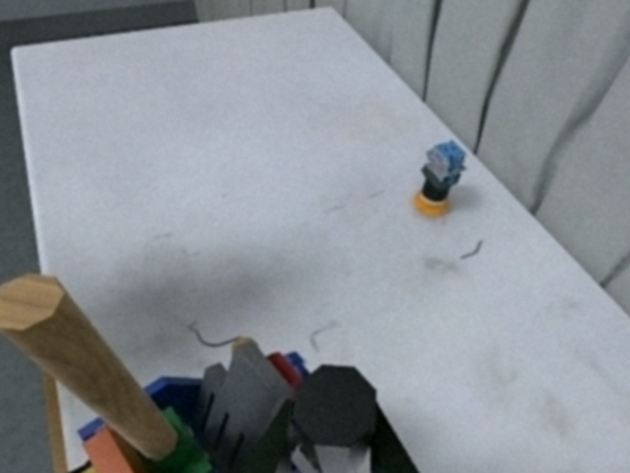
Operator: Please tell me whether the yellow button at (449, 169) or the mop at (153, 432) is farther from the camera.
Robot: yellow button
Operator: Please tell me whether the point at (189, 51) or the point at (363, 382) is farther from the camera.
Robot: point at (189, 51)
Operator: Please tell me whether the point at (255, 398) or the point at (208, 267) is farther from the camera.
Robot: point at (208, 267)
